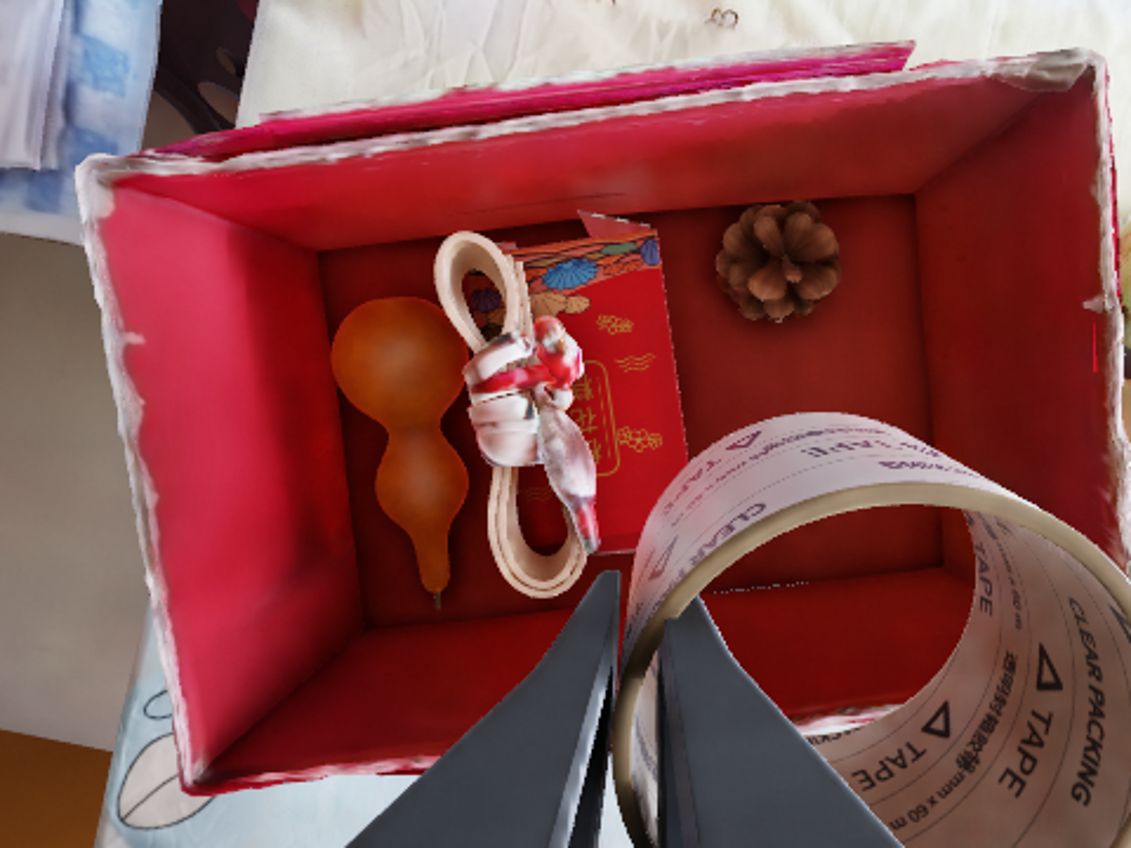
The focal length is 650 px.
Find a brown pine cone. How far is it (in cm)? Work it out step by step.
Pixel: (769, 279)
Edges: (736, 303), (819, 220)
Apparent size = sqrt((819 - 736)**2 + (303 - 220)**2) = 117 px
Real size ~ 4.7 cm
Depth = focal length * real size / apparent size = 650 * 4.7 / 117 = 26.1 cm
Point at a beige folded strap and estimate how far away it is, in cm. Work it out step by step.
Pixel: (517, 425)
Edges: (492, 242), (565, 588)
Apparent size = sqrt((565 - 492)**2 + (588 - 242)**2) = 354 px
Real size ~ 11.9 cm
Depth = focal length * real size / apparent size = 650 * 11.9 / 354 = 21.9 cm
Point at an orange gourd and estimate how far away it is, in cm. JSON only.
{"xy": [389, 366], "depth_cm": 24.4}
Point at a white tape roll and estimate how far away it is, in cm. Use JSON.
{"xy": [1028, 684], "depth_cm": 11.9}
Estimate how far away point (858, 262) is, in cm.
29.4
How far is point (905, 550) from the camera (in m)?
0.30
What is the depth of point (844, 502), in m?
0.08
